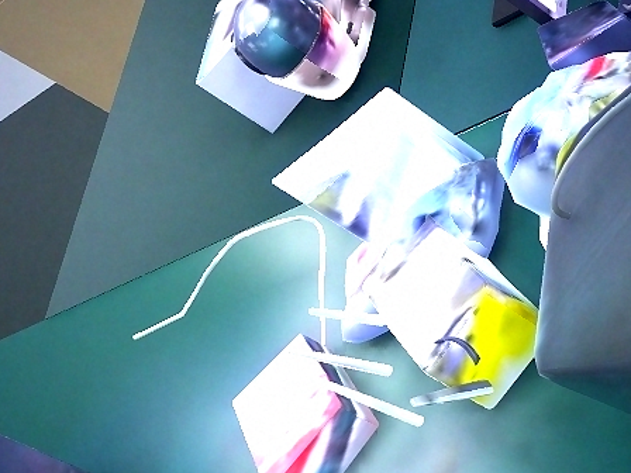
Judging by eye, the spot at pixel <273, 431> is 1.20 meters from the camera.
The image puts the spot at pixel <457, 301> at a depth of 1.04 meters.
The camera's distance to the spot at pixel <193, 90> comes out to 1.84 meters.
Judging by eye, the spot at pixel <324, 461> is 1.17 meters from the camera.
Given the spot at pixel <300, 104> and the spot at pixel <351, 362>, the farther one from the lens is the spot at pixel <300, 104>.
